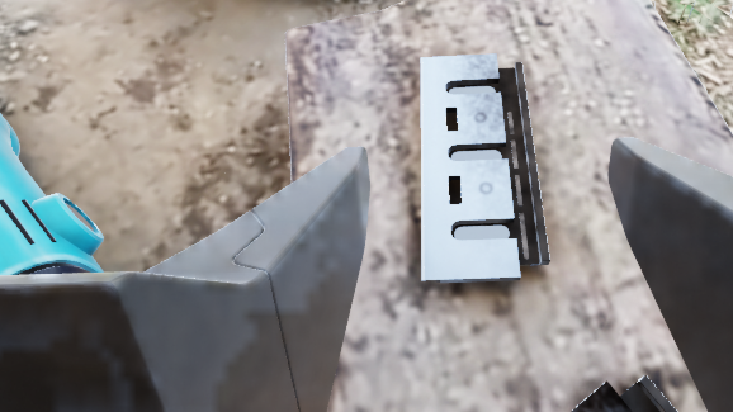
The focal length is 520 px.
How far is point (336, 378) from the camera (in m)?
0.141
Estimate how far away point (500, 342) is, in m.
0.143
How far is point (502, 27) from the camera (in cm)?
20.3
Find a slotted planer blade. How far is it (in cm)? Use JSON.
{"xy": [467, 112], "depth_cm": 17.6}
